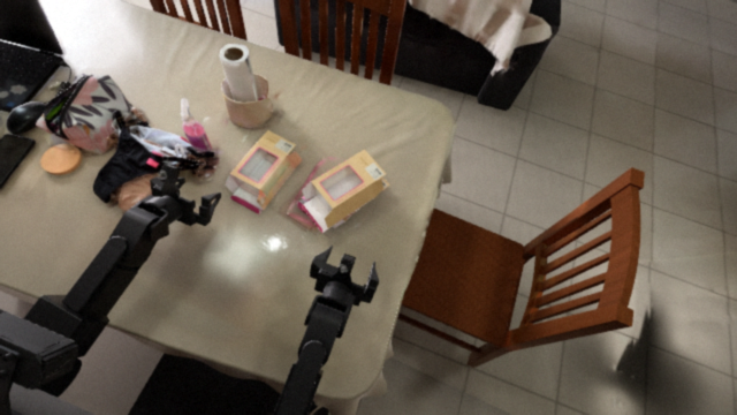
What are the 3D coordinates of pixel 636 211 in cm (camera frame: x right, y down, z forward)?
(60.6, 0.9, 87.3)

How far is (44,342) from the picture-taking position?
33.0 centimetres

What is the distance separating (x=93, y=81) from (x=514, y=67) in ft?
5.890

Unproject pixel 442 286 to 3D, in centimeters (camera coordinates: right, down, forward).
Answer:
(25.4, 27.0, 132.0)

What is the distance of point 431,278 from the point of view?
1329 millimetres

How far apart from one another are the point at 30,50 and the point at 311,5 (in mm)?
1234

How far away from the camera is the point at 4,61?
3.641ft

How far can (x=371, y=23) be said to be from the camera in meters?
1.233

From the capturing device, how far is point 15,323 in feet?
1.120

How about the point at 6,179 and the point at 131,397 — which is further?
the point at 131,397

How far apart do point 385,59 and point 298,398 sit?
107.5 cm

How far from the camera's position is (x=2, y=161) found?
0.976 m

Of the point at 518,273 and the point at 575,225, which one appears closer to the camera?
the point at 575,225

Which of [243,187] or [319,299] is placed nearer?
[319,299]

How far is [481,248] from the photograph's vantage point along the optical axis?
1.398m

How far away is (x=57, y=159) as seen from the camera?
99.4 cm

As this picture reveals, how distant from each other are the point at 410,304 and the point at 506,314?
32.7 cm
